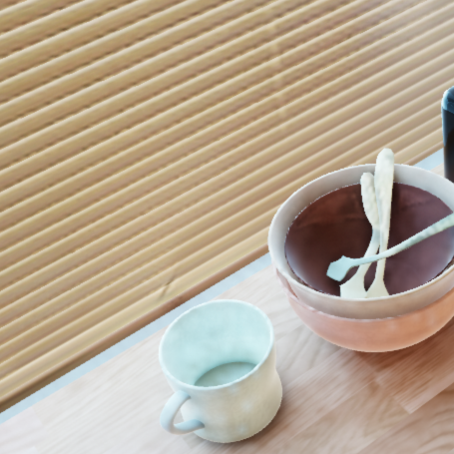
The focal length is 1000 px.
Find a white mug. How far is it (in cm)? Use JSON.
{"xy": [223, 349], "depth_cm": 93.7}
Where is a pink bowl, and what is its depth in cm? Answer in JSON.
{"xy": [370, 332], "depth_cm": 86.8}
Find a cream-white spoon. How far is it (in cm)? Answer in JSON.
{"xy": [381, 182], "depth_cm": 98.7}
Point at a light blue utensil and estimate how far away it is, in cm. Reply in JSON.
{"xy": [339, 270], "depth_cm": 96.0}
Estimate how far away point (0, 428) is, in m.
0.930
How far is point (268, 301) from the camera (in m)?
1.015
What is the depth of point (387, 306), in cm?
85.4
